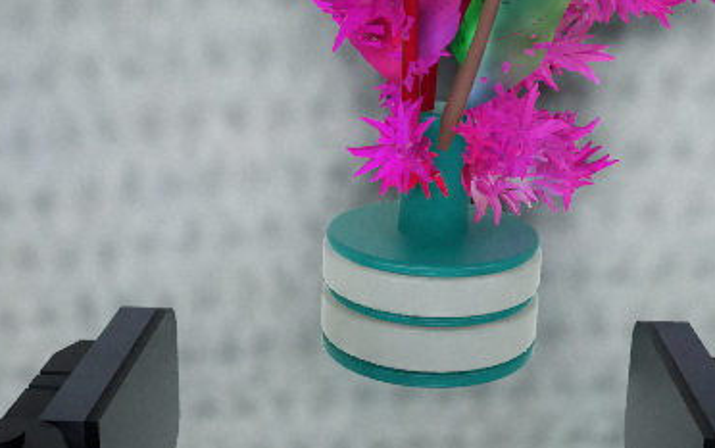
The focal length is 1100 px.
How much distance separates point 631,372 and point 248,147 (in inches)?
3.42

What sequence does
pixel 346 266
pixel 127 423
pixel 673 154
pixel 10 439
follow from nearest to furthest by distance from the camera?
1. pixel 10 439
2. pixel 127 423
3. pixel 346 266
4. pixel 673 154

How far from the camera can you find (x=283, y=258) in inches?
8.38

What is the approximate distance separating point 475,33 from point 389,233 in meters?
0.038

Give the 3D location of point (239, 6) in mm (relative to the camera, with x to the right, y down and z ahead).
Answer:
(-21, -39, 199)

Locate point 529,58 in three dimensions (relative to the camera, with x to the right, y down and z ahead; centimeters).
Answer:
(2.7, -2.6, 17.1)

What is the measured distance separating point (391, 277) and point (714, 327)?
3.00 inches

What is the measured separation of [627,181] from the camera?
204mm

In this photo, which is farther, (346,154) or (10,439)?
(346,154)

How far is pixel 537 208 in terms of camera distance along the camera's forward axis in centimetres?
20.7

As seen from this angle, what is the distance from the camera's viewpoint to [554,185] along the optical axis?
0.191m

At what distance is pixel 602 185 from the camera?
0.205 meters

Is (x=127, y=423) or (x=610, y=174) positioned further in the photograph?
(x=610, y=174)

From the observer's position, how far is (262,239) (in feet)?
0.695

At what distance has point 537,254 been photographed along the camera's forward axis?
0.600 ft

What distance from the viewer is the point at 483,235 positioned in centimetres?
18.5

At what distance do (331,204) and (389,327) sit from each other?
0.135 feet
